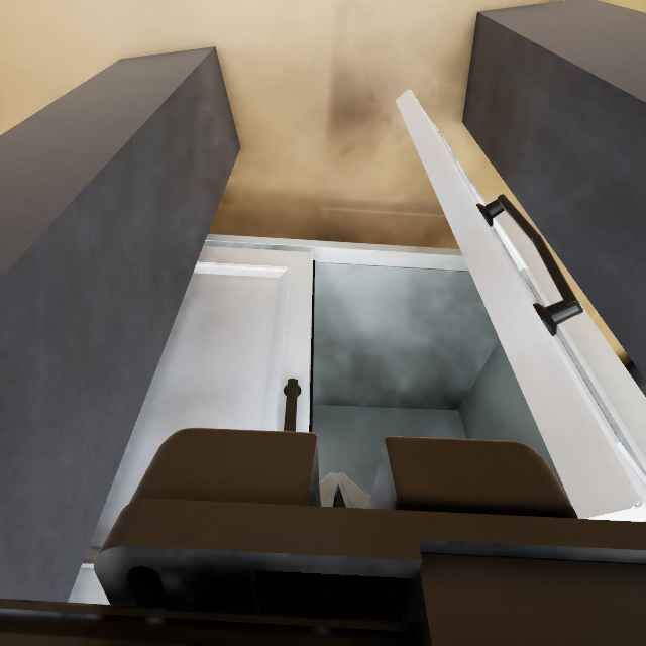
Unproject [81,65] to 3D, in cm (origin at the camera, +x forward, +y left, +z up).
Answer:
(56.7, 35.1, 37.4)

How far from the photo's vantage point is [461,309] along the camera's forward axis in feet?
2.148

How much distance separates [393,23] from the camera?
0.534 meters

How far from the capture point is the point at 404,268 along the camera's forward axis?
59.4 centimetres

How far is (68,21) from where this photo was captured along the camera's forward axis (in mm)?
531

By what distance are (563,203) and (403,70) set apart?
35.8 cm

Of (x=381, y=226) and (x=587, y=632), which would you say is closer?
(x=587, y=632)

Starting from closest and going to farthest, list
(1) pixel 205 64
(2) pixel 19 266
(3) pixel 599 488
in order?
(3) pixel 599 488 → (2) pixel 19 266 → (1) pixel 205 64

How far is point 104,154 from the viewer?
0.288 metres

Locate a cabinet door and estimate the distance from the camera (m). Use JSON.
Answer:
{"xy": [589, 433], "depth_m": 0.132}

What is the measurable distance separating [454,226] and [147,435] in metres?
0.311

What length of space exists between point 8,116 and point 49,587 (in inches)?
28.14

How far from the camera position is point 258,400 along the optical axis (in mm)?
390

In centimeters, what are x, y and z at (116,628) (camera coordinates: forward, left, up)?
(3.7, 2.0, -2.9)

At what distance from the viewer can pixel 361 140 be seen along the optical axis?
644 mm

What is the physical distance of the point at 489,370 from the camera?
0.743m

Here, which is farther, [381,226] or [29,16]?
[381,226]

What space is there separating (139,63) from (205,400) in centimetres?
46.4
